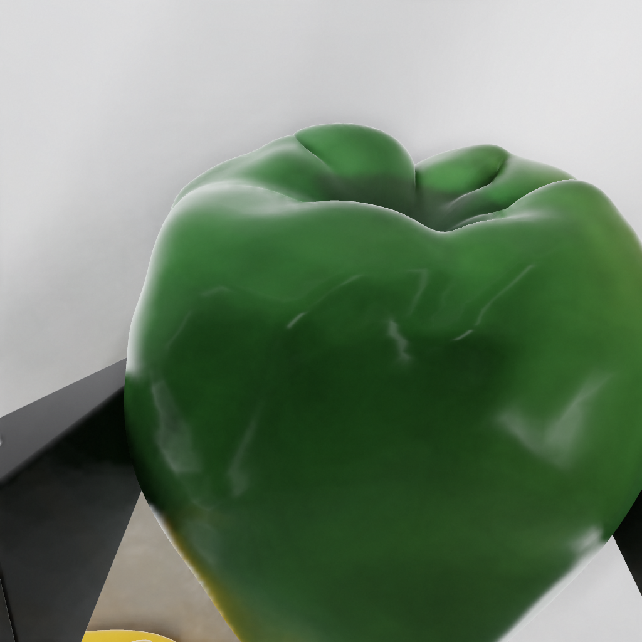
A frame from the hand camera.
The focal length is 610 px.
Give me the depth of the spot at (268,518). (in centimeters) Answer in a sentence. The range from the camera to the spot at (268,518) is 7.0 cm.
The spot at (167,422) or the spot at (558,88): which one is nearer the camera? Answer in a sentence. Measured from the camera, the closer of the spot at (167,422) and the spot at (558,88) is the spot at (167,422).
Depth to the spot at (125,600), please. (in centimeters) Answer in a sentence. The spot at (125,600) is at a depth of 18.8 cm.
Please report the distance between the lens and the spot at (148,497). (in centimeters) Answer in a sentence. In camera coordinates, the spot at (148,497) has a depth of 8.1 cm.
